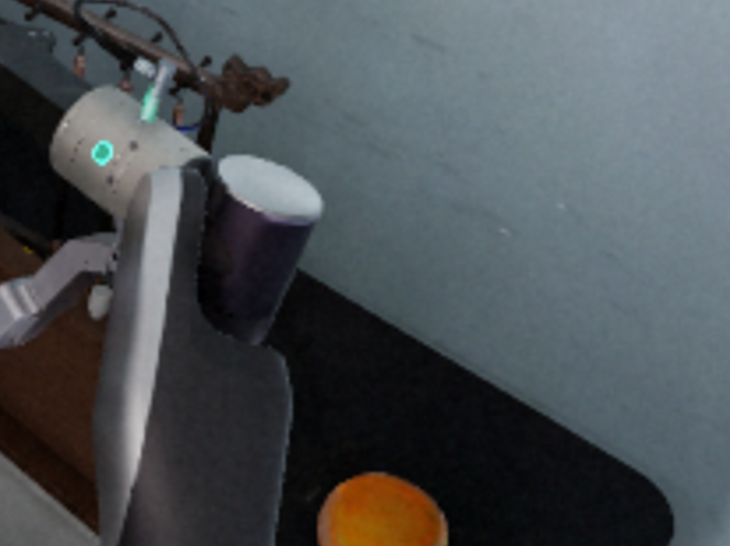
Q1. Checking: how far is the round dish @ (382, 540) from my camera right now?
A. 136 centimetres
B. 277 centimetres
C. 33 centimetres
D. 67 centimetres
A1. A.

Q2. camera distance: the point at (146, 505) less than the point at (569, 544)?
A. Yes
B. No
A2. A.

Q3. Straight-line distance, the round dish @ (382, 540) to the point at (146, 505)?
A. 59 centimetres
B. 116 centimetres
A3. A.

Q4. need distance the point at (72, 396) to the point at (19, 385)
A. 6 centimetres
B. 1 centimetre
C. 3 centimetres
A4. A.

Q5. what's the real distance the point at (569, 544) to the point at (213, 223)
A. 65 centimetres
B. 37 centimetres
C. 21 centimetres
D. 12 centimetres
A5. A.

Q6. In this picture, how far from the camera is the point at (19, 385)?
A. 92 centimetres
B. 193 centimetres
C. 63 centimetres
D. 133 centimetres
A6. D.

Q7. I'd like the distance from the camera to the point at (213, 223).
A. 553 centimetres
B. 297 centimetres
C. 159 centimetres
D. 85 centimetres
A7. D.

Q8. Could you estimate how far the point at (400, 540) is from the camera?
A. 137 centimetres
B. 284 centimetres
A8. A.

